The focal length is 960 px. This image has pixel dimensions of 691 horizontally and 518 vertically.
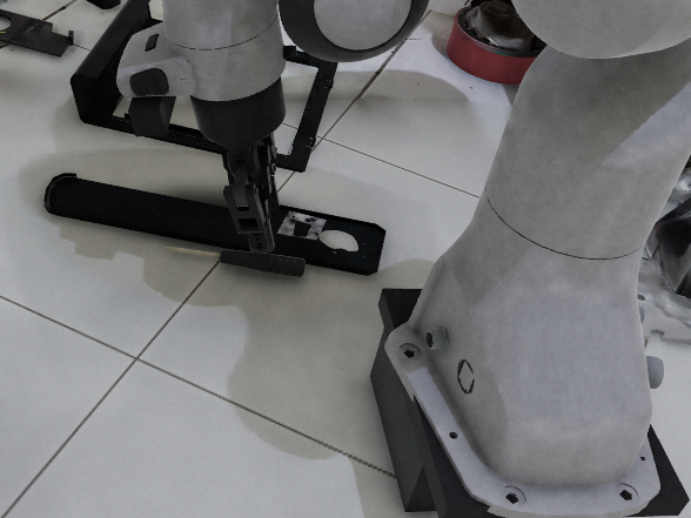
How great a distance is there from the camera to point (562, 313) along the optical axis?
2.015ft

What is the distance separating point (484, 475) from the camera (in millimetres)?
627

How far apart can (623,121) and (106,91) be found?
2.329ft

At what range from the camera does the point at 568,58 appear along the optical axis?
58.5 cm

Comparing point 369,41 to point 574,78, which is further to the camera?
point 369,41

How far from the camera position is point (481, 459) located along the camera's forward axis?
25.01 inches

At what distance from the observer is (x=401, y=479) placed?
745 mm

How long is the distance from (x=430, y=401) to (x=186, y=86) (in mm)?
299

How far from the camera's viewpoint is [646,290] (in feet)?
3.247

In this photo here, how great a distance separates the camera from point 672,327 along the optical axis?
0.955m

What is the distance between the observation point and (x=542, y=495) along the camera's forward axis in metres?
0.623

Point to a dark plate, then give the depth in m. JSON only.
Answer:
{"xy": [18, 34], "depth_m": 1.154}

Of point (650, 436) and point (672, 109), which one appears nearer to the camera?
point (672, 109)

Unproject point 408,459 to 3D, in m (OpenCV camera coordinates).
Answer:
(0.048, 0.154, 0.730)

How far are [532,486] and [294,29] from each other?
33.5cm

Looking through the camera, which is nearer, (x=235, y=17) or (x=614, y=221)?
(x=614, y=221)

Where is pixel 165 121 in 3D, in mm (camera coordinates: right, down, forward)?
(-142, -109, 750)

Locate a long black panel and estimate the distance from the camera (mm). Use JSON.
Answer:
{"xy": [170, 215], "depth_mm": 953}

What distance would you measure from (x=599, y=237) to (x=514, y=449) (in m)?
0.143
